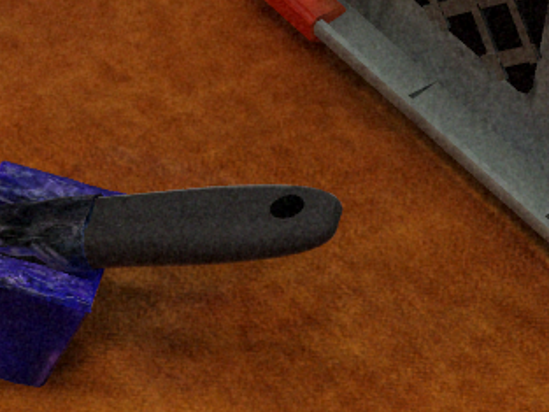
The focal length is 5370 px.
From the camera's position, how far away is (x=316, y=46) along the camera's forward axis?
1.575 metres

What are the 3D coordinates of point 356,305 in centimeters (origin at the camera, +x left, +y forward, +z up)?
(-2.3, 149.5, -2.8)

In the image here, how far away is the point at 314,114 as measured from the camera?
155.2 cm

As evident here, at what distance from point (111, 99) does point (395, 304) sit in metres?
0.118

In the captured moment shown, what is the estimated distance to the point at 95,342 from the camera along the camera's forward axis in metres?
1.482

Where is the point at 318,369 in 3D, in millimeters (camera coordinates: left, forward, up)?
(-12, 1477, -45)

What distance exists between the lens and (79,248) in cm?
144.7

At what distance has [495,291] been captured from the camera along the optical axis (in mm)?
1501

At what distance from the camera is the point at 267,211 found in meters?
1.434

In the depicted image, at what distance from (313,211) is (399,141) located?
11.9 centimetres

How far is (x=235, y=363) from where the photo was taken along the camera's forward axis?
147.7 cm

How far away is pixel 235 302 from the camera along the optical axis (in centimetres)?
149.5

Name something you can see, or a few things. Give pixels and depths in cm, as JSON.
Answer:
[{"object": "black handled slotted spatula", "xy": [41, 237], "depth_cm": 145.1}]
